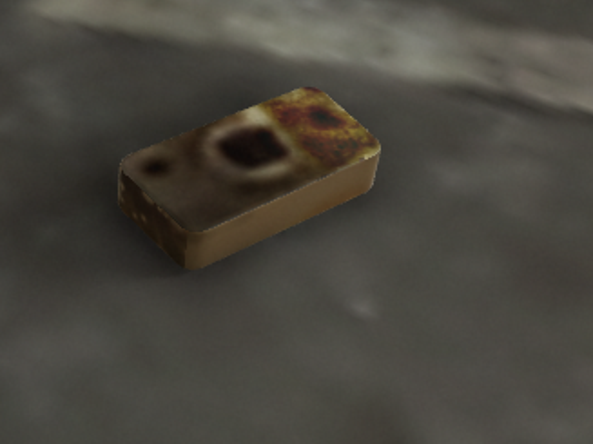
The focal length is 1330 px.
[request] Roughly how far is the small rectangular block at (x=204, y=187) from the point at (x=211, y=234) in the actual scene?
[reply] They're about 0.3 in apart.
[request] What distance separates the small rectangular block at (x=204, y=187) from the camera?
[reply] Close to 7.9 in.
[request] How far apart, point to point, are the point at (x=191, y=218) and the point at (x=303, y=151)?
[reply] About 1.0 in, straight-line.
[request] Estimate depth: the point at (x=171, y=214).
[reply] It's roughly 7.8 in from the lens.
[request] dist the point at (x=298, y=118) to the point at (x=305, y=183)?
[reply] 0.6 in or so.
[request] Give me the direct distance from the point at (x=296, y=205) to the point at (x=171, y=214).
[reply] I'd say 0.8 in.
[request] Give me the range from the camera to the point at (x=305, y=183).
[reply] Roughly 8.1 in from the viewpoint.
